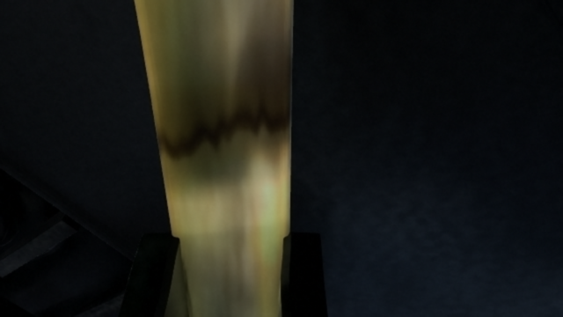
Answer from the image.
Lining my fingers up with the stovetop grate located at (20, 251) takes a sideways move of 13 centimetres left.
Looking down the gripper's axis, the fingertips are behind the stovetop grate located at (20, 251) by 13 centimetres.
